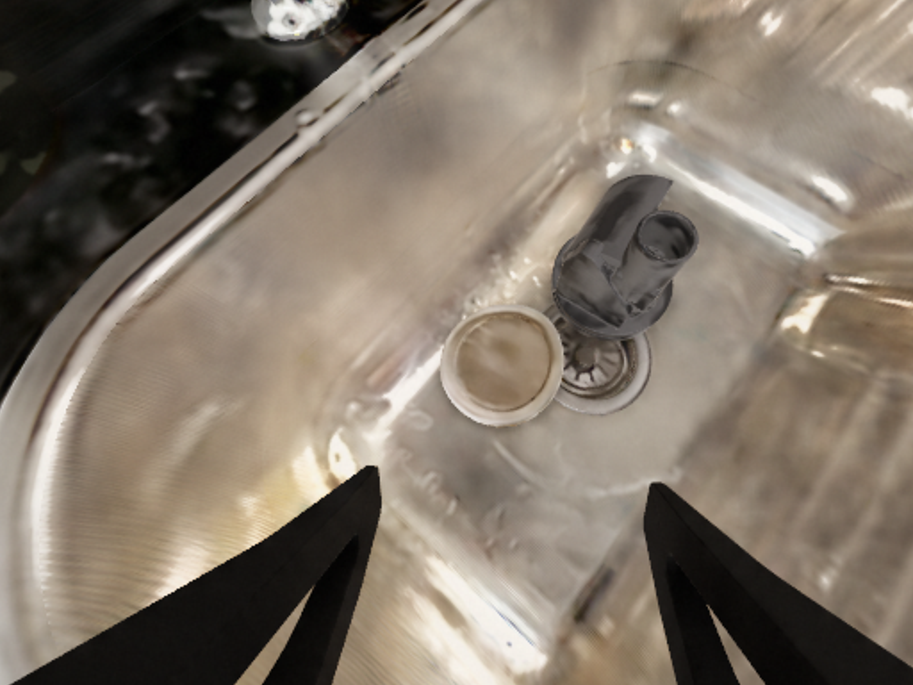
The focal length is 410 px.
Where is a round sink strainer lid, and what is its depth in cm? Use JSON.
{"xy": [485, 355], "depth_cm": 32.4}
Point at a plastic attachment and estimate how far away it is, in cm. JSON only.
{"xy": [635, 254], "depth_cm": 22.3}
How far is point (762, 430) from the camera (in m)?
0.28
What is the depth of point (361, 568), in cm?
9.1
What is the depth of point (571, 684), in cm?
24.6
